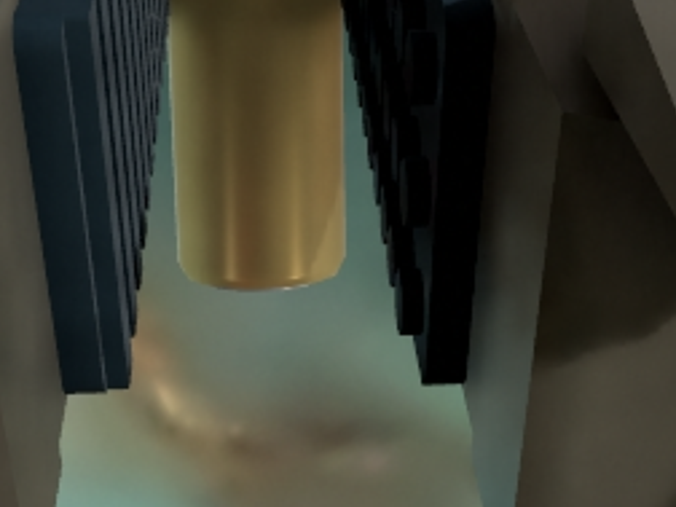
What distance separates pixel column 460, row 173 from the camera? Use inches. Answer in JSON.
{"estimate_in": 2.2}
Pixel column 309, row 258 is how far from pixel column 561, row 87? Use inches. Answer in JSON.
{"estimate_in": 2.4}
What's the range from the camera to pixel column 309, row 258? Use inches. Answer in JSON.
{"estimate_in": 4.0}
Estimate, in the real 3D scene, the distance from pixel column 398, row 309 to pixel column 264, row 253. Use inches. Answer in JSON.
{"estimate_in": 1.6}
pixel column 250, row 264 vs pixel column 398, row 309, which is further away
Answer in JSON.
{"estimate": "pixel column 250, row 264"}
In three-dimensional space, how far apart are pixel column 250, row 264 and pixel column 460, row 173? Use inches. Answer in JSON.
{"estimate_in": 1.9}
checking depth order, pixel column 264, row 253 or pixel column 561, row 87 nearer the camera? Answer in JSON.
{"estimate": "pixel column 561, row 87"}
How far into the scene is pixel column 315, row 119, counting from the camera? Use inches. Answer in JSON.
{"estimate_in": 3.9}
